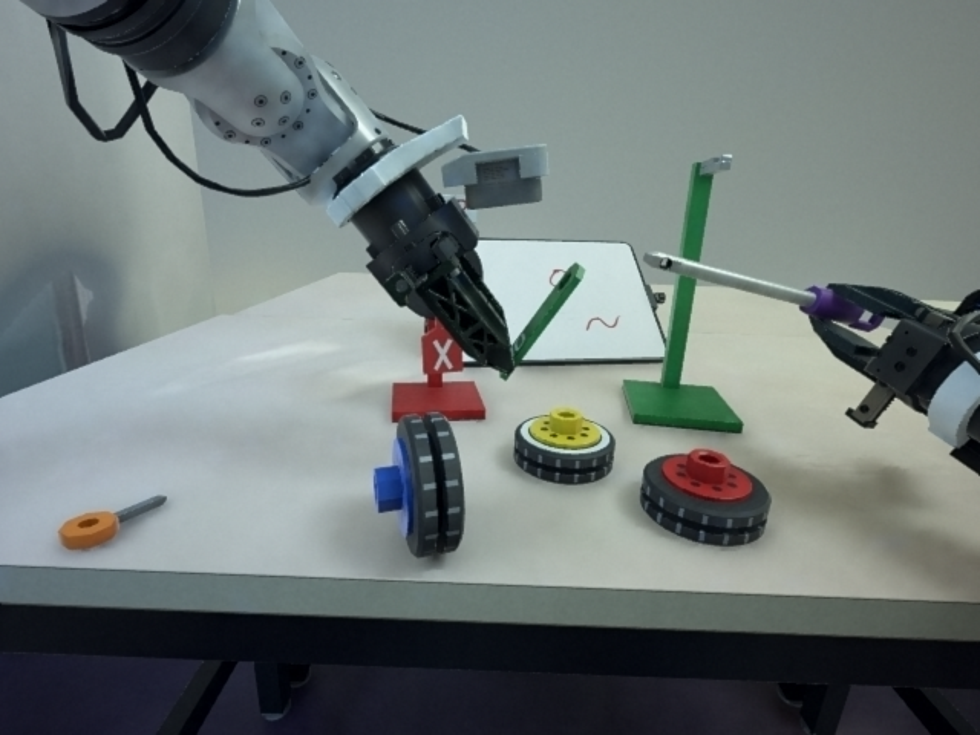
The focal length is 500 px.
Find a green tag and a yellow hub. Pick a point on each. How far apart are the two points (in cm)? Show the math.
Green tag: at (525, 343), depth ~ 30.4 cm
Yellow hub: at (553, 432), depth ~ 35.1 cm
Offset in the image plane ~ 6.5 cm
Depth offset = 35.1 - 30.4 = 4.7 cm
Distance = sqrt(offset in the image plane**2 + depth offset**2) = sqrt(6.5**2 + 4.7**2) = 8.0 cm
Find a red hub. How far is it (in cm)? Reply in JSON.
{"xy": [692, 480], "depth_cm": 29.5}
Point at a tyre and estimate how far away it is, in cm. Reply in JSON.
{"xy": [703, 516], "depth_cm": 27.1}
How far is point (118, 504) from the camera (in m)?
0.294
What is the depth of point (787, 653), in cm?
26.9
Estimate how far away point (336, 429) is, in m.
0.403
